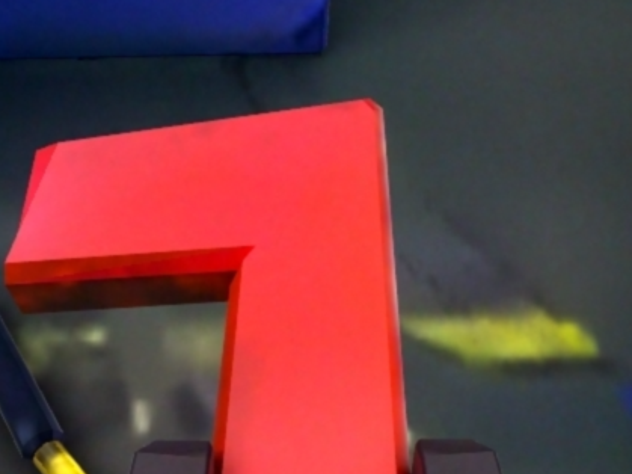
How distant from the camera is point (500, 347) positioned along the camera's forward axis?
36.0 cm

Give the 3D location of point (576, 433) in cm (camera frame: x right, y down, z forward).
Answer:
(10.0, 7.5, 33.5)

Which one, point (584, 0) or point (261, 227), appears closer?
point (261, 227)

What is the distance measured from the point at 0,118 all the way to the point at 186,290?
378 millimetres

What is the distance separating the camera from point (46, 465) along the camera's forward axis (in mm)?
315

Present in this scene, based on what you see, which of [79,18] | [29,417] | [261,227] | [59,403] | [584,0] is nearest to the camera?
[261,227]

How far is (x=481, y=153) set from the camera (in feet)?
1.405

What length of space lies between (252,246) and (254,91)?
36.1 cm

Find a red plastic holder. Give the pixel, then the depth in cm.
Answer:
(332, 384), 10.1 cm

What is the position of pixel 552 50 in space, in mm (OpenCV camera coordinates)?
(126, -99, 473)

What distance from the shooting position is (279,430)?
0.320 feet

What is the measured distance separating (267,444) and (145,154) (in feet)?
0.142

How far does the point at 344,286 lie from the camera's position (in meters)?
0.107

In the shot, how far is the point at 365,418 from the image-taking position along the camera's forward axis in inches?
3.88

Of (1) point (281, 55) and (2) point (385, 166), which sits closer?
(2) point (385, 166)

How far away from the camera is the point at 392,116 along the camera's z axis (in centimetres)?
44.6

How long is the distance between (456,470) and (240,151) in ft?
0.168

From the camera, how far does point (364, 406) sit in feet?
0.326
